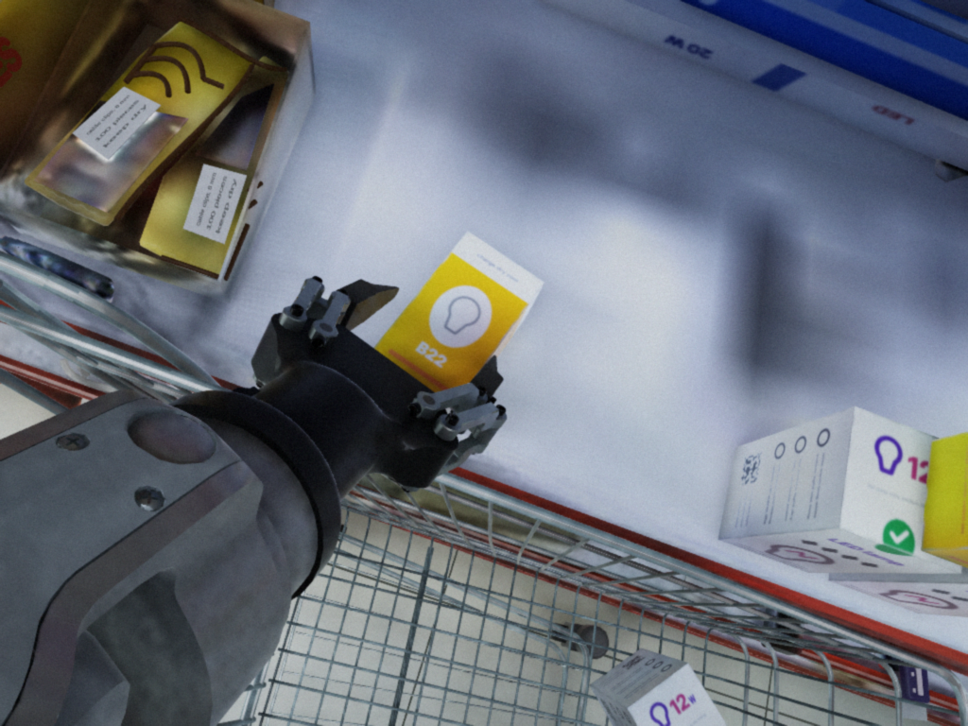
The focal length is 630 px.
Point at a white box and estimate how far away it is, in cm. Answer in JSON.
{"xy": [852, 499], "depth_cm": 31.1}
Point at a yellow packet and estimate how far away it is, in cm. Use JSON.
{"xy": [207, 71], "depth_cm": 42.7}
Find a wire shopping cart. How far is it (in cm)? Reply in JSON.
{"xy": [584, 642], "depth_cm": 63.9}
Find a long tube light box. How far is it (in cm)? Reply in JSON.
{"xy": [705, 39], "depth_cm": 51.8}
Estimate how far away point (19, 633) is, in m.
0.083
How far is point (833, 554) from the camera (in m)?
0.354
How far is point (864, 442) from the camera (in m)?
0.322
